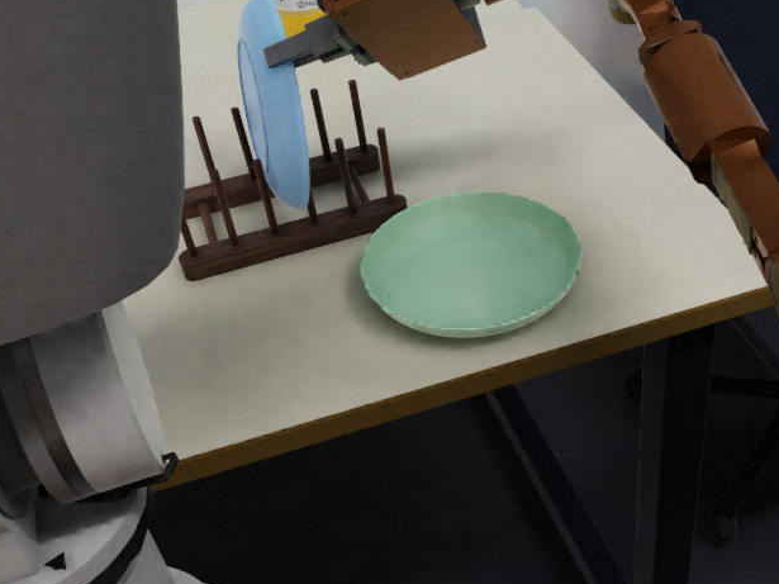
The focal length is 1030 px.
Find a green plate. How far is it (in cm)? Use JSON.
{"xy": [532, 247], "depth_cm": 94.1}
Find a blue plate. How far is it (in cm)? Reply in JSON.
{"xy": [285, 164], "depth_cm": 87.1}
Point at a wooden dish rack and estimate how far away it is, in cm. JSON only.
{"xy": [367, 162], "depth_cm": 104.2}
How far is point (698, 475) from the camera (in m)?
1.080
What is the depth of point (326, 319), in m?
0.889
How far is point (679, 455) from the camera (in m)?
1.043
